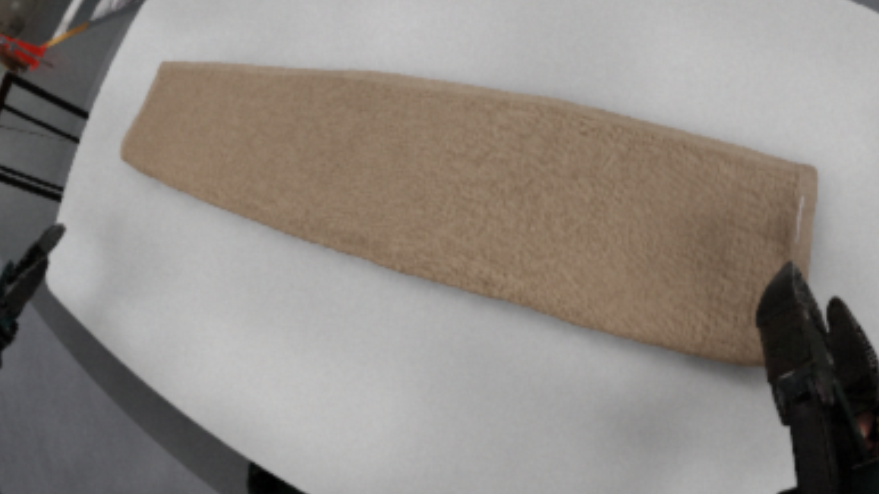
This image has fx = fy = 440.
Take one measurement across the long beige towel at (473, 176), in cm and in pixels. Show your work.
Real size ≈ 16.2 cm
Edges: (445, 284), (497, 88)
Size in pixels = √((497 − 445)² + (284 − 88)²) = 203 px
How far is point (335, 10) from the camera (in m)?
0.41
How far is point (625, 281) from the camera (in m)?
0.29
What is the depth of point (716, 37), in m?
0.31
